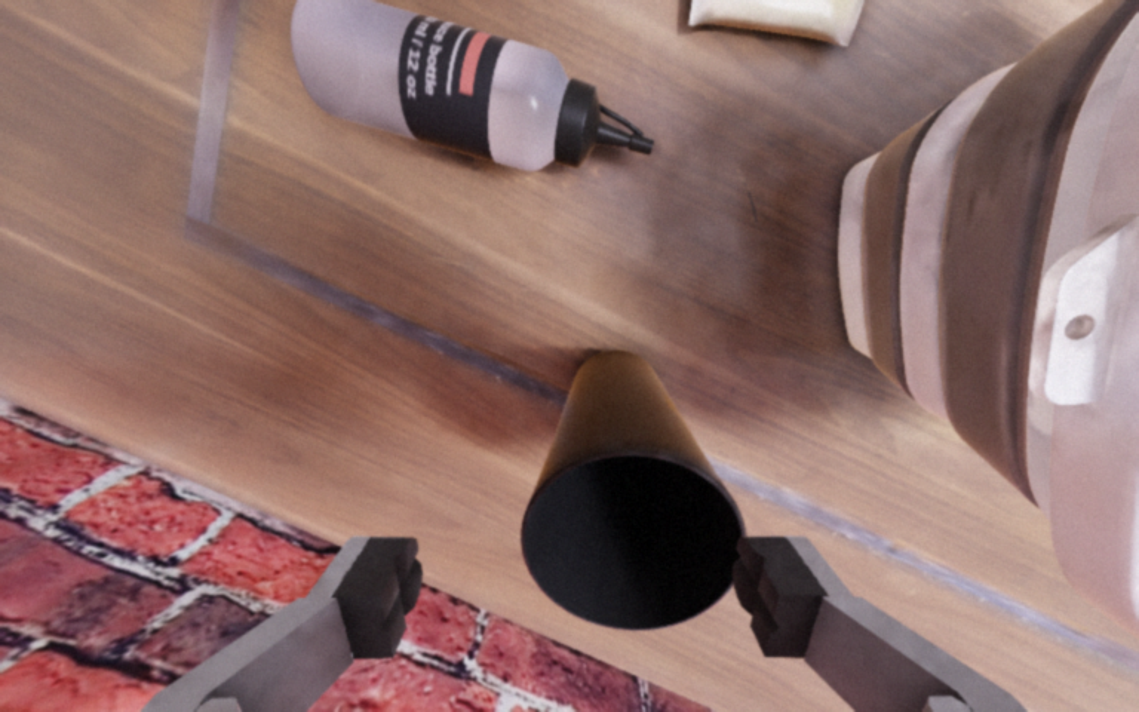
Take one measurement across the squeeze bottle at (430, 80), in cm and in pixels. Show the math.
True span ≈ 14.8 cm
Edge pixels: (291, 41), (559, 116)
Apparent span = sqrt((559 - 291)^2 + (116 - 41)^2) = 278 px
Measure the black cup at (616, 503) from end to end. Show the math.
True span ≈ 8.8 cm
Edge pixels: (525, 561), (702, 451)
Apparent span = sqrt((702 - 525)^2 + (561 - 451)^2) = 208 px
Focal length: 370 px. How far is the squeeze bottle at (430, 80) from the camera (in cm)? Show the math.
Depth = focal length * true span / apparent span = 370 * 14.8 / 278 = 19.7 cm
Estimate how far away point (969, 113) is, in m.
0.150
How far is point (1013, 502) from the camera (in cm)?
31.0
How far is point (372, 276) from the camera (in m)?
0.297
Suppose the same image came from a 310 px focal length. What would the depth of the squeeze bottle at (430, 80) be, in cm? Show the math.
Depth = focal length * true span / apparent span = 310 * 14.8 / 278 = 16.5 cm
